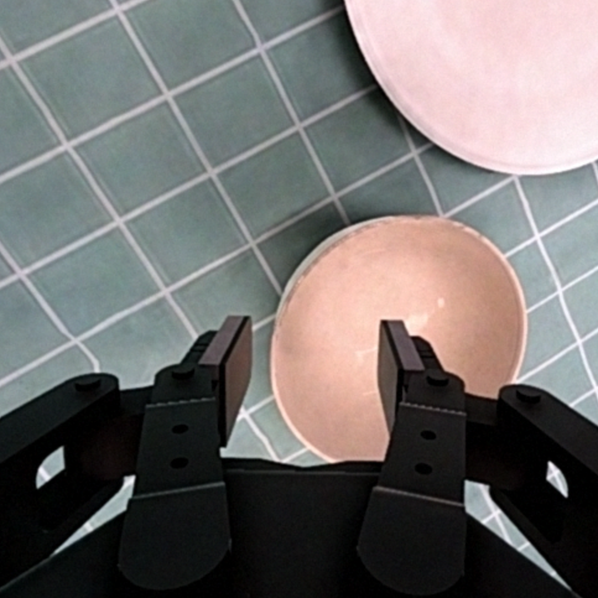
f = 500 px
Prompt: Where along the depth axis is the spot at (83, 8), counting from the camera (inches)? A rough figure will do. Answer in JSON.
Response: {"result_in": 8}

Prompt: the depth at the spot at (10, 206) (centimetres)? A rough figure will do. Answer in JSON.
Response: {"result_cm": 22}

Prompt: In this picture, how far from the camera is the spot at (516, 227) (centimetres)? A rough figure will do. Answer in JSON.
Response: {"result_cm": 27}

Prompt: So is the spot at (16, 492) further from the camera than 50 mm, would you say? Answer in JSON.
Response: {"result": true}

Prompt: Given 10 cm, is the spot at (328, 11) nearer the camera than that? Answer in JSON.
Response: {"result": false}

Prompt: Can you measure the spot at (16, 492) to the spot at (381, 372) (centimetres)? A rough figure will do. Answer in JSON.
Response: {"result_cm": 9}

